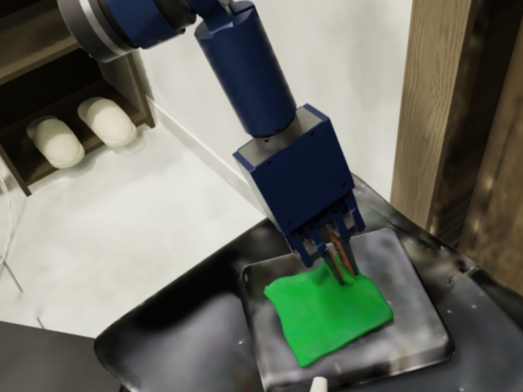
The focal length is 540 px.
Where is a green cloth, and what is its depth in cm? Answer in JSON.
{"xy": [350, 310], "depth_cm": 58.5}
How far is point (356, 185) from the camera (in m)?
0.770
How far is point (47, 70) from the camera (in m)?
1.639
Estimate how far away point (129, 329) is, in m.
0.666
